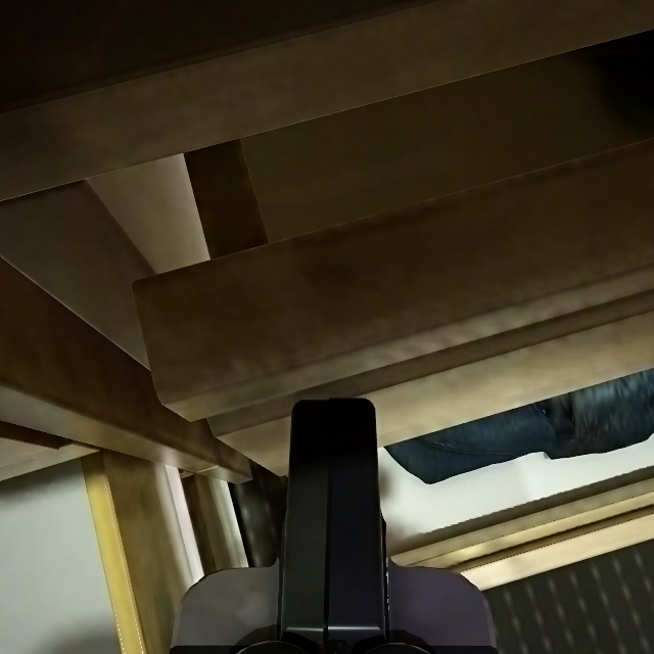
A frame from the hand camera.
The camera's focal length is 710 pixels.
From the tips of the fingers, how far forward along the approach axis is the spot at x=247, y=126 in cm? A rough figure will do.
2 cm.
From the fingertips, how far forward (along the gripper axis) is the spot at x=33, y=447 in cm? A rough figure will do.
11 cm.
The spot at x=33, y=447 on the left side of the tool? Reply YES or NO.
YES.
Horizontal alignment with the spot at x=52, y=251 requires moving which way, left or right?
Left.
Is the spot at x=247, y=126 leftward or rightward of the gripper?
Left.
